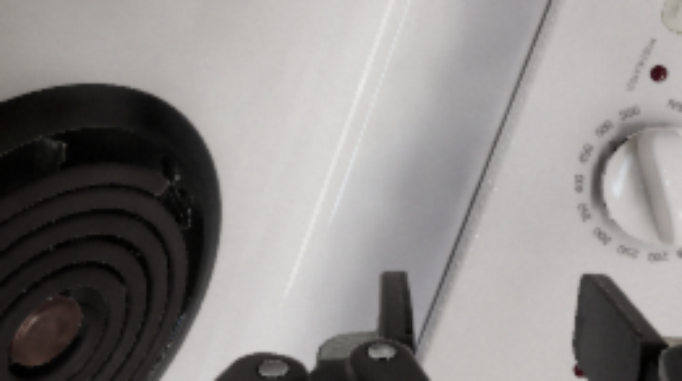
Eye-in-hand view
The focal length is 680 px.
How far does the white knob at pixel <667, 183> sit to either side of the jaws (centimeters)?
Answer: Should be 9.1 cm right.
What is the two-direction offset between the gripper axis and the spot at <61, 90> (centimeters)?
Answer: You'd move 13.6 cm left and 4.3 cm up.
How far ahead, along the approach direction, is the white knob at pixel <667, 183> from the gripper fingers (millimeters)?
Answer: Approximately 110 mm.
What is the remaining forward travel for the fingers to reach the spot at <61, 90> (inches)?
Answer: 3.2 in or so.
